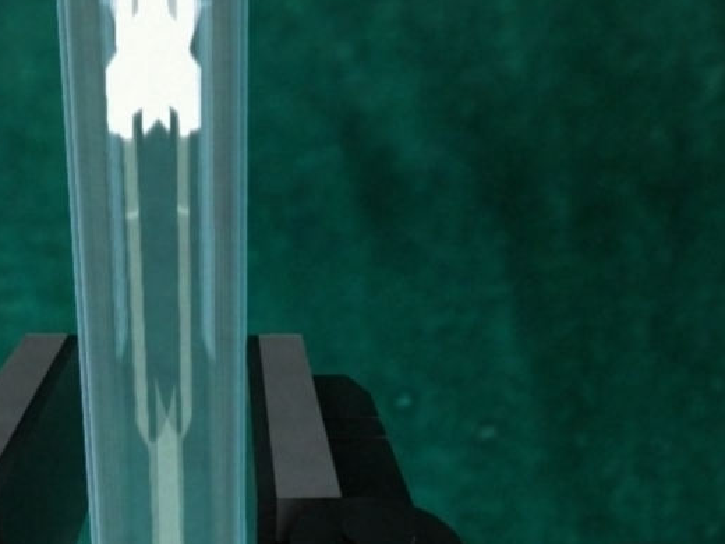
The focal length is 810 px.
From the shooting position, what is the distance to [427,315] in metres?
0.19

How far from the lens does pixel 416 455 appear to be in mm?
198

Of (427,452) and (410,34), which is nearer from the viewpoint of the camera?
(410,34)

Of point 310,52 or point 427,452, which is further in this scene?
point 427,452

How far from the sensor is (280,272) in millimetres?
180

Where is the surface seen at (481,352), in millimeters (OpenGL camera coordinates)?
(26, -18, -192)

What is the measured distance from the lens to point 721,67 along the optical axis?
0.18 meters

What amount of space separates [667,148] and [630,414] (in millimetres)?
63

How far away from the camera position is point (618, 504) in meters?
0.21

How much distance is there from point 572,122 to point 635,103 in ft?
0.04

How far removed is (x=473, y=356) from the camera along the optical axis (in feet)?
0.63

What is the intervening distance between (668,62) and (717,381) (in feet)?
0.25

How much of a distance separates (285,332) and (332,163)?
0.130 feet

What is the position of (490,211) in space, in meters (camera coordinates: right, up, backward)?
(0.027, 0.013, -0.182)

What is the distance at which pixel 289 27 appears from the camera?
0.538ft

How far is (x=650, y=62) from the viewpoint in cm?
17.7

